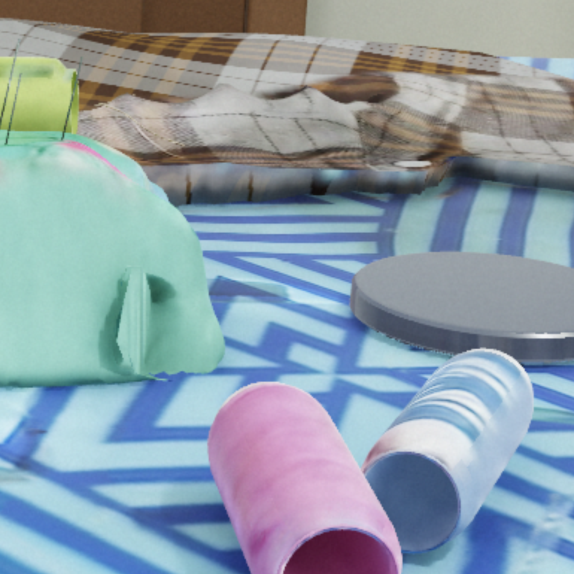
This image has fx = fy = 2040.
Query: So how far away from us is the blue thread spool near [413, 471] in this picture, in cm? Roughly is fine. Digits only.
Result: 35
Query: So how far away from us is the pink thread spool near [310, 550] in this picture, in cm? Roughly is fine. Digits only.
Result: 32
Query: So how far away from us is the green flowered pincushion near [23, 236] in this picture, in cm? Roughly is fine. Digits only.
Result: 40
